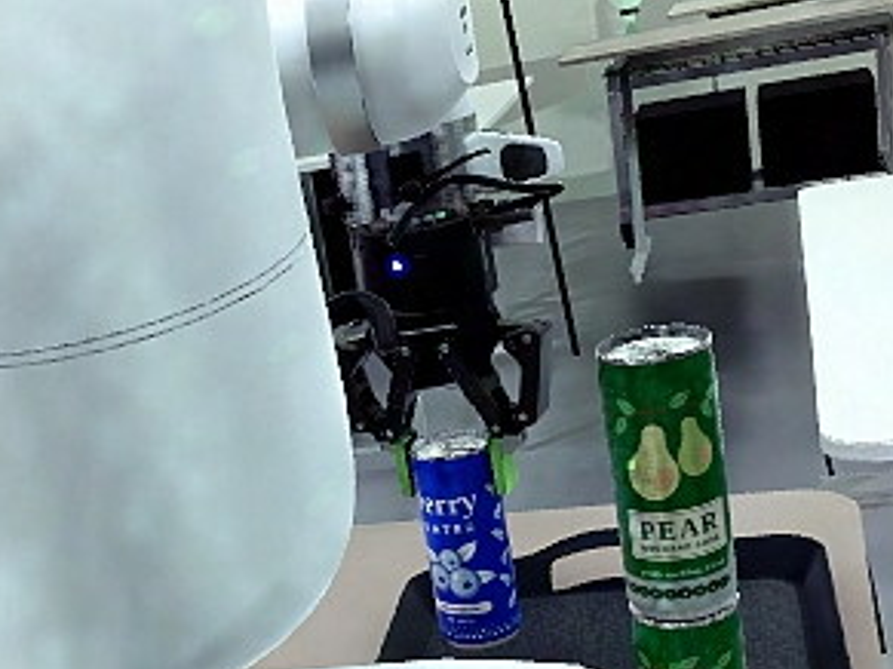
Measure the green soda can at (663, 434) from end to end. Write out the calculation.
Actual size ≈ 14.0 cm
Edges: (650, 325), (687, 619)
Size in pixels = √((687 − 650)² + (619 − 325)²) = 296 px
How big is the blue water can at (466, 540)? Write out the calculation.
Actual size ≈ 13.9 cm
Edges: (448, 430), (485, 647)
Size in pixels = √((485 − 448)² + (647 − 430)²) = 220 px
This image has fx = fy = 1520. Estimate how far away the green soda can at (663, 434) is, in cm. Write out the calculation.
Depth = focal length × actual size / size in pixels = 1520 × 14.0 / 296 = 71.9 cm
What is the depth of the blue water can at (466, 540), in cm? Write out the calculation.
Depth = focal length × actual size / size in pixels = 1520 × 13.9 / 220 = 96.0 cm
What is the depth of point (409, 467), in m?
0.954
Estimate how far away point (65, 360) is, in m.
0.343
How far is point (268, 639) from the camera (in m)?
0.397
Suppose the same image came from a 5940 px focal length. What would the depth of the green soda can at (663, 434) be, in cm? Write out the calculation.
Depth = focal length × actual size / size in pixels = 5940 × 14.0 / 296 = 280.9 cm
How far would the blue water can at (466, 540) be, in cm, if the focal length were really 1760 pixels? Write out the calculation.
Depth = focal length × actual size / size in pixels = 1760 × 13.9 / 220 = 111.2 cm
